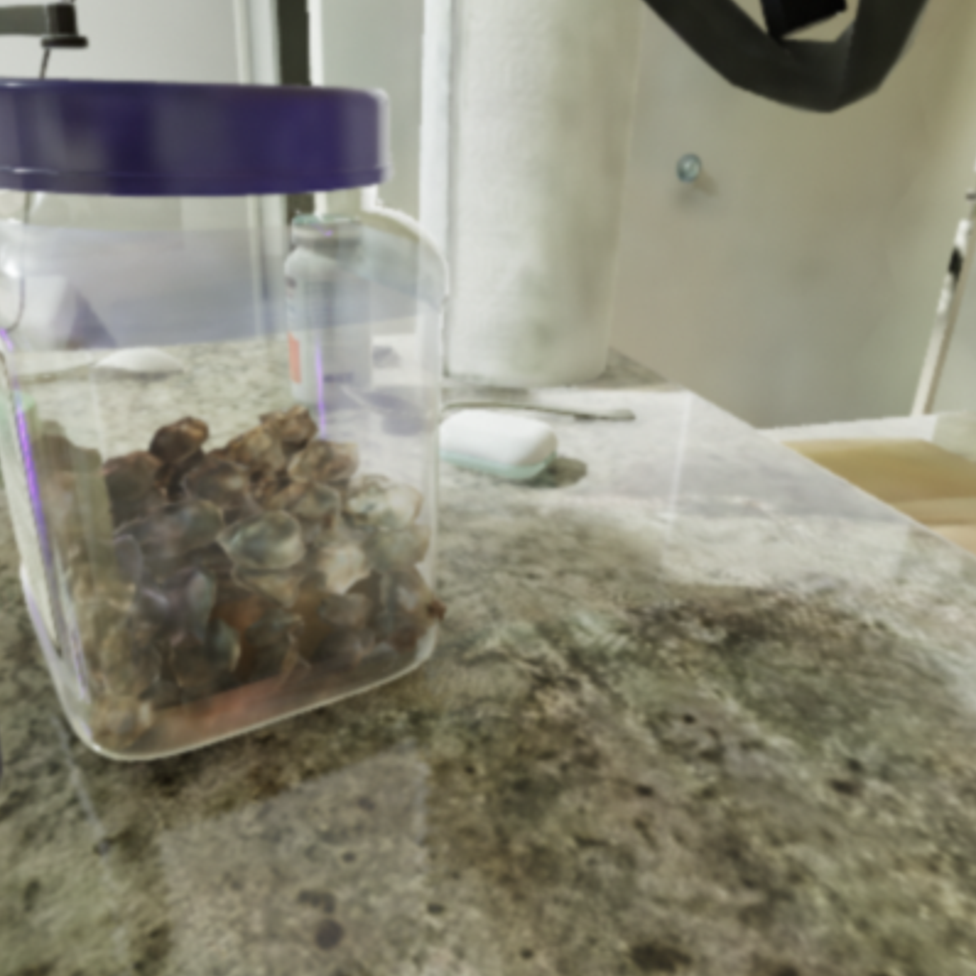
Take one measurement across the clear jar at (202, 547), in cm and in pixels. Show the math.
Actual size ≈ 14.3 cm
Edges: (200, 196), (204, 745)
Size in pixels = √((204 − 200)² + (745 − 196)²) = 549 px
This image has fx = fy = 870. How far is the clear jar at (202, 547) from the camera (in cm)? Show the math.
Distance = focal length × actual size / size in pixels = 870 × 14.3 / 549 = 22.7 cm
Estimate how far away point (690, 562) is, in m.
0.36
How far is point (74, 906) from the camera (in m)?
0.20
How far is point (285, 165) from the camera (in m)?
0.20
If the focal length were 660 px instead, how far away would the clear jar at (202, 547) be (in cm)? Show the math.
Distance = focal length × actual size / size in pixels = 660 × 14.3 / 549 = 17.2 cm
